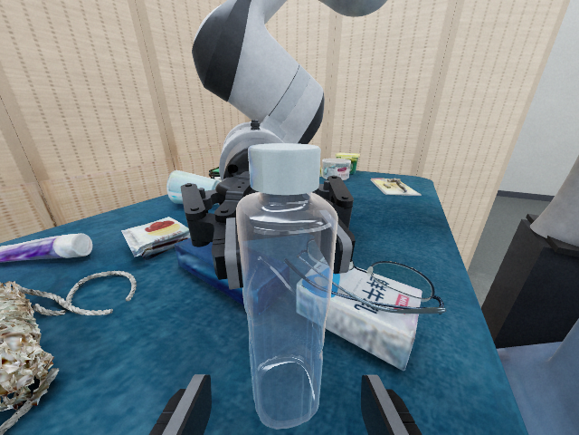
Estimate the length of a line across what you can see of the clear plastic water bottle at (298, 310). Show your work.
True size ≈ 4.3 cm
Edges: (245, 310), (328, 310)
Size in the image = 328 - 245 = 83 px
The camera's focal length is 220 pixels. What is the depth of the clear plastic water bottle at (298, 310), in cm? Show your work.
Distance = focal length · true size / size in the image = 220 · 4.3 / 83 = 11.4 cm
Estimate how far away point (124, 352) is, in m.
0.197
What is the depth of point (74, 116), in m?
0.817
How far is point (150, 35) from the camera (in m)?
0.942
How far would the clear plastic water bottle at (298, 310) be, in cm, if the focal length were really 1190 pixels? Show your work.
Distance = focal length · true size / size in the image = 1190 · 4.3 / 83 = 61.7 cm
